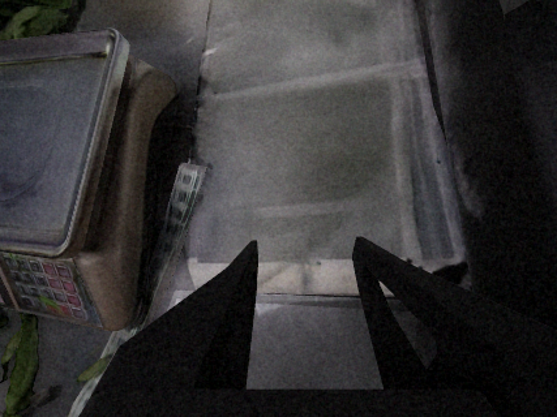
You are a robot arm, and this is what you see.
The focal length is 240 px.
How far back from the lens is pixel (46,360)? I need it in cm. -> 33.1 centimeters.
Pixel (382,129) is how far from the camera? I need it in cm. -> 27.8 centimeters.
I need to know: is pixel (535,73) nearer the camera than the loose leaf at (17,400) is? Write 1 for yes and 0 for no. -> 1
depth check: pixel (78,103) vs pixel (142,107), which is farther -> Pixel (142,107).
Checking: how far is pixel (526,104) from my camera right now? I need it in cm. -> 24.7 centimeters.
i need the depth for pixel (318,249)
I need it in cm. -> 26.9 centimeters.
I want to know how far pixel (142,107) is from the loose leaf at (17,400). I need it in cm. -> 40.3 centimeters.
